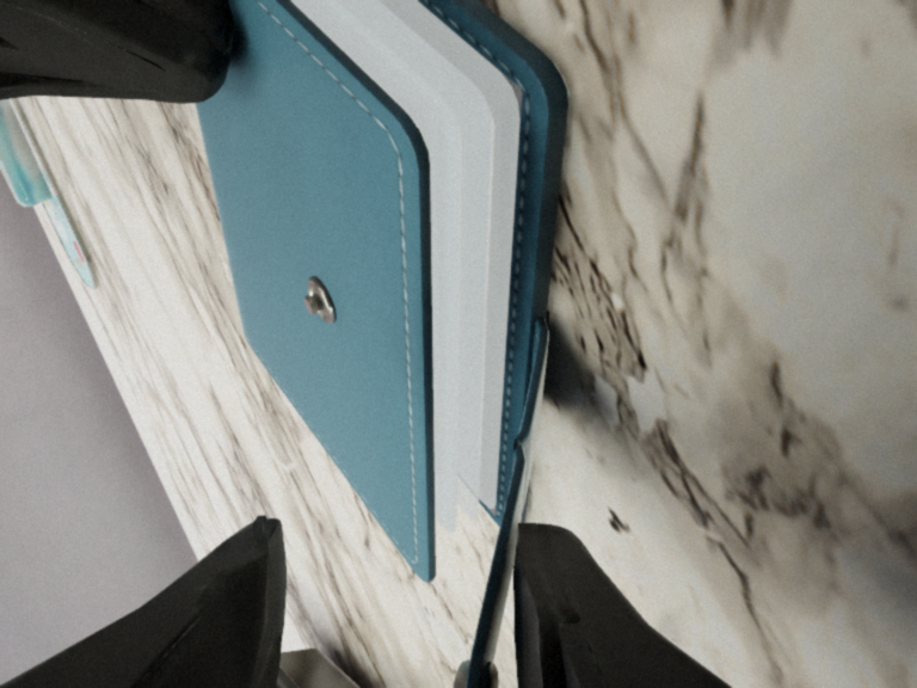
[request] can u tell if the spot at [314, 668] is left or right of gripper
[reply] left
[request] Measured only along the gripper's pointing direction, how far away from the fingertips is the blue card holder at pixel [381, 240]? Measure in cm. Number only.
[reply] 3.0
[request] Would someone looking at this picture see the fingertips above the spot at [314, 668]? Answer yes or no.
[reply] Yes
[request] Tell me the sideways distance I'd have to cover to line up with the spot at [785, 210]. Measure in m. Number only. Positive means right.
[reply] +0.040
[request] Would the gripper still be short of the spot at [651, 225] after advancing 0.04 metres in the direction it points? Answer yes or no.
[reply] No
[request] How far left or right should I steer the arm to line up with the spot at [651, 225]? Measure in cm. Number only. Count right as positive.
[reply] +3.0
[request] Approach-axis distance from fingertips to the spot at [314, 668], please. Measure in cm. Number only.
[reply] 12.9
